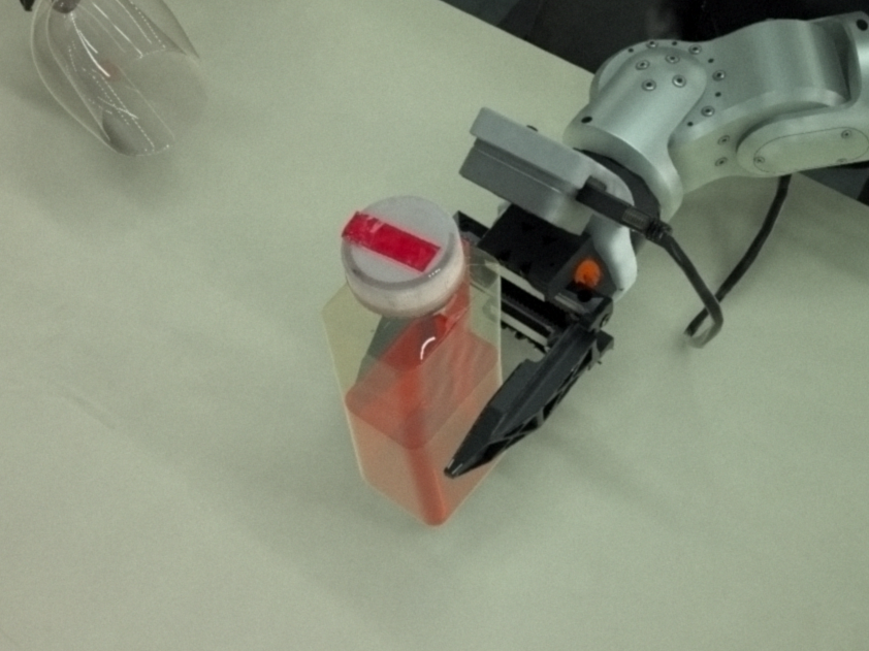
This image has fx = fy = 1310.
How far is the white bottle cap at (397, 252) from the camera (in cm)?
41.1
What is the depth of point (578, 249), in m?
0.50
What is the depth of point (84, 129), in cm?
69.2
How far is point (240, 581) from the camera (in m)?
0.55
